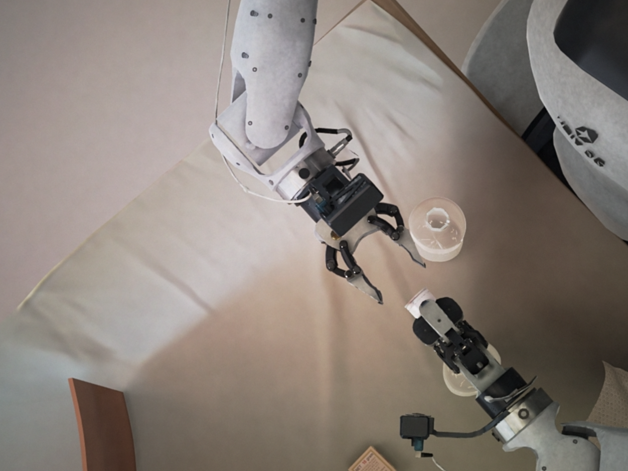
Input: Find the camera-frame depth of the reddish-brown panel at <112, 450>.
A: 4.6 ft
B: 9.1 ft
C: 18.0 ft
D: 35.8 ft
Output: B: 9.1 ft
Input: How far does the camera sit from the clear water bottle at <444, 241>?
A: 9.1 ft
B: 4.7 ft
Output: A: 9.1 ft
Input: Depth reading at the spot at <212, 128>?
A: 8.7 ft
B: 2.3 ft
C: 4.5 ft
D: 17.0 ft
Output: A: 8.7 ft
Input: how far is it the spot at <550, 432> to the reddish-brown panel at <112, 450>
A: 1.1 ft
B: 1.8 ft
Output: B: 1.8 ft
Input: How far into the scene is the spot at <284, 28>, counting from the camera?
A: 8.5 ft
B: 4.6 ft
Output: A: 8.5 ft
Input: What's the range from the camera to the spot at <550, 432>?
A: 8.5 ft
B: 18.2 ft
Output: A: 8.5 ft
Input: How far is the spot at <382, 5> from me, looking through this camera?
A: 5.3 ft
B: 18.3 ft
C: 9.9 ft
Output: C: 9.9 ft
